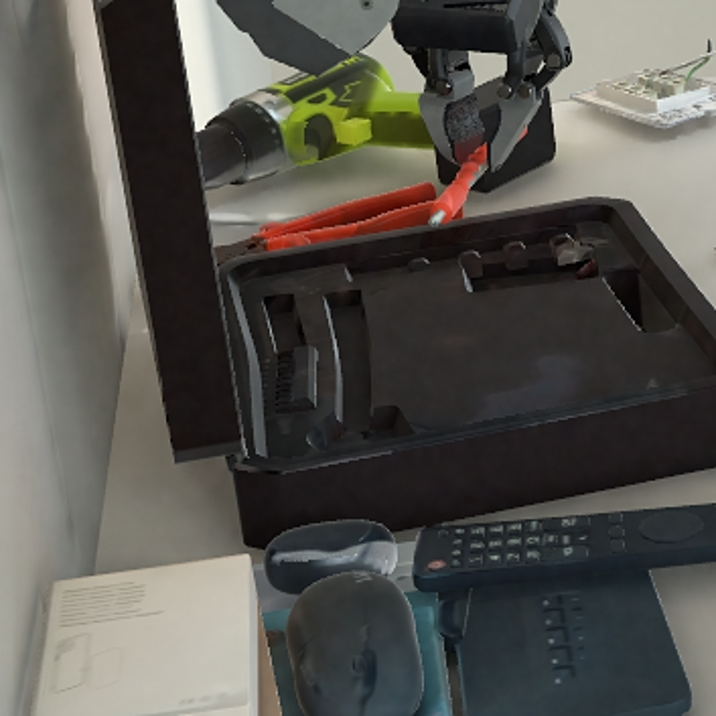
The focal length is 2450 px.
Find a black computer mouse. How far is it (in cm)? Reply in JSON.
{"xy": [374, 652], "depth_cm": 102.2}
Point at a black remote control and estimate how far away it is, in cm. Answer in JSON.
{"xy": [449, 568], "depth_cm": 111.3}
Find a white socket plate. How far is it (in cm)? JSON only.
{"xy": [629, 96], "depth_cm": 175.1}
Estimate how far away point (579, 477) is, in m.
1.210
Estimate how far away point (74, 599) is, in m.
1.014
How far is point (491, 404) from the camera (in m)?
1.242
